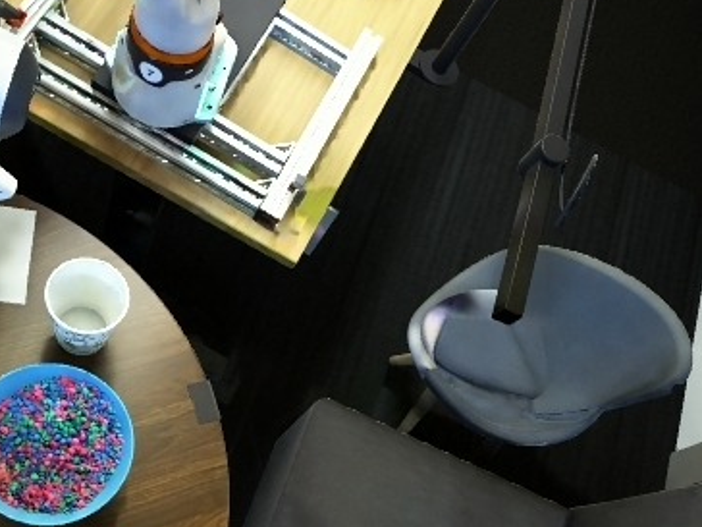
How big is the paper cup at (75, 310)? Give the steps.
True size ≈ 10.5 cm
Edge pixels: (56, 337), (109, 265)
Size in the image = √((109 − 56)² + (337 − 265)²) = 89 px
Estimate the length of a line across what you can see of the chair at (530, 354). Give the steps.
True size ≈ 44.1 cm
Edge pixels: (486, 256), (568, 439)
Size in the image = √((568 − 486)² + (439 − 256)²) = 201 px
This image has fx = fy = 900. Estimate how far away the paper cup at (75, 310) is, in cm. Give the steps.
Distance = focal length × true size / size in the image = 900 × 10.5 / 89 = 106.2 cm
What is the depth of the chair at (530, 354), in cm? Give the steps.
Distance = focal length × true size / size in the image = 900 × 44.1 / 201 = 197.5 cm
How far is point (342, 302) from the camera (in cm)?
239.2
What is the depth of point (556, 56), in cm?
98.7
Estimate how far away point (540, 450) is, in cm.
243.6
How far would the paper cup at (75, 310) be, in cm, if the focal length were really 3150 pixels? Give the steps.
Distance = focal length × true size / size in the image = 3150 × 10.5 / 89 = 371.6 cm
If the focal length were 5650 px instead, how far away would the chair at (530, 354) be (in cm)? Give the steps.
Distance = focal length × true size / size in the image = 5650 × 44.1 / 201 = 1239.6 cm
